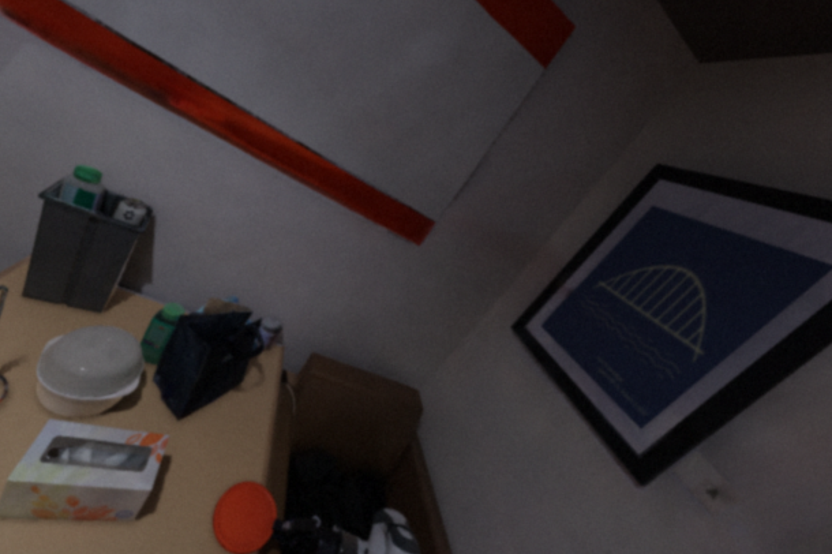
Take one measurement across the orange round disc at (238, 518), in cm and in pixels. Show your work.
Actual size ≈ 15.3 cm
Edges: (213, 518), (275, 518)
Size in pixels = 275 - 213 = 62 px
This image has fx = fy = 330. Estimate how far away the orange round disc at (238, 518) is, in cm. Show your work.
Depth = focal length · actual size / size in pixels = 330 · 15.3 / 62 = 81.4 cm
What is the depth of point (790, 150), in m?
0.883
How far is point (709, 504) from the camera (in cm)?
72.5
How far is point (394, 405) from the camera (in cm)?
144.6
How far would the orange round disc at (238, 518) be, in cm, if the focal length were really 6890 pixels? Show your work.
Depth = focal length · actual size / size in pixels = 6890 · 15.3 / 62 = 1700.3 cm
